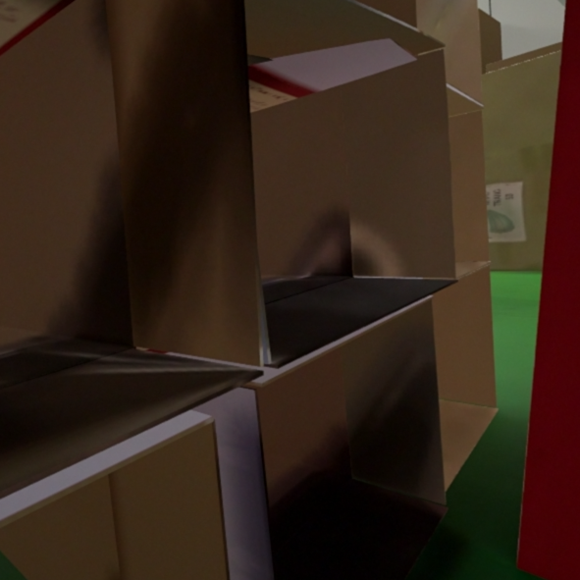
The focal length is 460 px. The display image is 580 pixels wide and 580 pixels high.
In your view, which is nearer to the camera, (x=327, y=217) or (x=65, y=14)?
(x=65, y=14)

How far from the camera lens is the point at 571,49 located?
264 millimetres

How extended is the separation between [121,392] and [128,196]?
95mm

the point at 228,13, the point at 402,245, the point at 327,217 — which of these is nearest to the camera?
the point at 228,13

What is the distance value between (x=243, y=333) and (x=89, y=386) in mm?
61

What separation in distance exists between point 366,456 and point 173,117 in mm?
335

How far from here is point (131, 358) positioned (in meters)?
0.204

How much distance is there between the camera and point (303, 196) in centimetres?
40.0

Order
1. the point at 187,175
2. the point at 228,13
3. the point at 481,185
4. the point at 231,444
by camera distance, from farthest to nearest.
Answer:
the point at 481,185, the point at 231,444, the point at 187,175, the point at 228,13

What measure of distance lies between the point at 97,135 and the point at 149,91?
0.147 feet

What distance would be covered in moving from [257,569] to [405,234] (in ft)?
0.799

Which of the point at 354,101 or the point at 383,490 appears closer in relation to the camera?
the point at 354,101

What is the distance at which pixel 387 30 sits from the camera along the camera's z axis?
0.883ft

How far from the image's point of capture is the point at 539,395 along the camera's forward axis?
0.960 feet

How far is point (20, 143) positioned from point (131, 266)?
12.7 cm

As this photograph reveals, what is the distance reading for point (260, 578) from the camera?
0.679ft

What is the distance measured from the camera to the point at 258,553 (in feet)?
0.673

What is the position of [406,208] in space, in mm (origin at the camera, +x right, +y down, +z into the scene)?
(88, -62, 349)

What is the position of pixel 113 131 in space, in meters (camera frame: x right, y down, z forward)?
(-0.083, -0.075, 0.209)

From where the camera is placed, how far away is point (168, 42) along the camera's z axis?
0.179 m

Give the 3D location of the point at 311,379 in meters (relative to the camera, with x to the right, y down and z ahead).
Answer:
(0.020, 0.083, 0.433)

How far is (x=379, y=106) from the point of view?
0.346m

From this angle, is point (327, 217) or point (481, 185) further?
point (481, 185)
